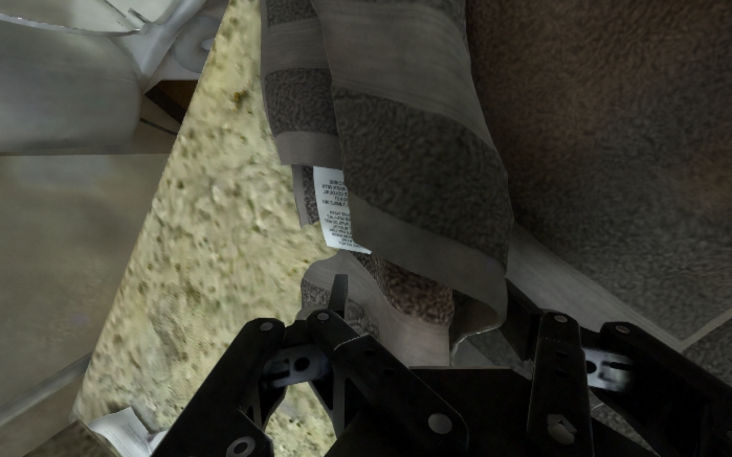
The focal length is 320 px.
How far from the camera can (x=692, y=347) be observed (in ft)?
0.511

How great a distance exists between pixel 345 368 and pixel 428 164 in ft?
0.226

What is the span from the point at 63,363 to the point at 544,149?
1.973ft

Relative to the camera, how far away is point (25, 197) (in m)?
0.592

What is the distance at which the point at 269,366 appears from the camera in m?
0.104

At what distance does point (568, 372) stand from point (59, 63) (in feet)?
2.862

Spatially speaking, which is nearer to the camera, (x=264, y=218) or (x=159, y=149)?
(x=264, y=218)

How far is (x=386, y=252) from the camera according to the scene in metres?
0.118

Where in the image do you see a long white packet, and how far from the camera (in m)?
(124,440), 0.341 m

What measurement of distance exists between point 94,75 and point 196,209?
0.647 meters

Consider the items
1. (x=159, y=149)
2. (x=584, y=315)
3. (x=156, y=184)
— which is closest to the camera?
(x=584, y=315)

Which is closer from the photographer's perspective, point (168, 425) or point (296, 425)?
point (296, 425)

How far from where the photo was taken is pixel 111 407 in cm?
35.6

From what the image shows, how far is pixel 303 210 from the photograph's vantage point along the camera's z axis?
0.214m

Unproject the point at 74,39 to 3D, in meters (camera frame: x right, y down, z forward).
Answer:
(-0.587, -0.384, 0.648)

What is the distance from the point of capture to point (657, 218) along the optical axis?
0.137 metres

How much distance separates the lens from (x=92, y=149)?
2.596 ft

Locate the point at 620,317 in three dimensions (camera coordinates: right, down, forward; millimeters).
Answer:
(127, 44, 156)
